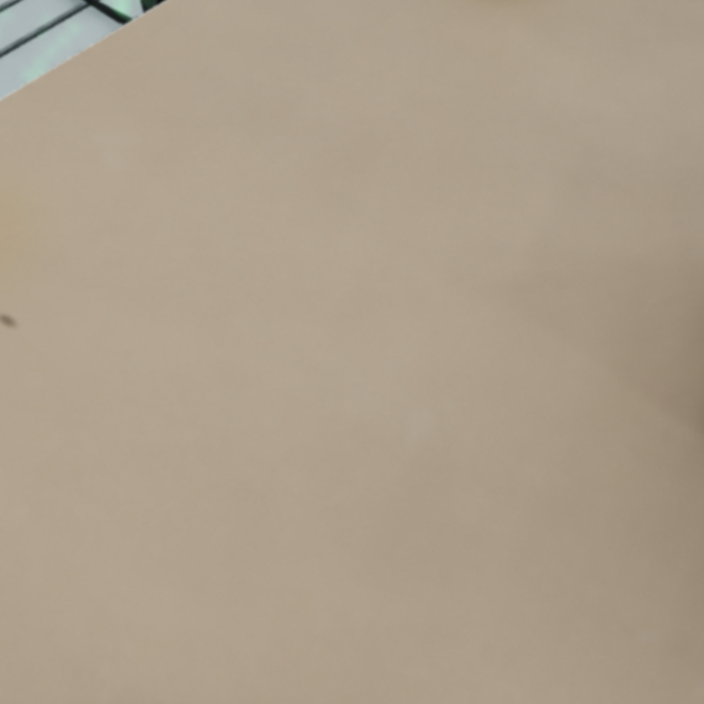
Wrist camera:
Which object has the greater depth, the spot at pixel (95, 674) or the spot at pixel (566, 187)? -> the spot at pixel (566, 187)
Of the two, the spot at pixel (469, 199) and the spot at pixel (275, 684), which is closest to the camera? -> the spot at pixel (275, 684)
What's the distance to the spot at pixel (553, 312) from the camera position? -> 17.6 centimetres
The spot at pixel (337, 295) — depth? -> 17.6 centimetres
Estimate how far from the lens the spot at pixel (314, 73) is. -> 22.2 centimetres
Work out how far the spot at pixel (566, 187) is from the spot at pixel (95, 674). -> 13.1 centimetres
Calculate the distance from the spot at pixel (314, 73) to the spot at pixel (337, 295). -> 6.9 centimetres
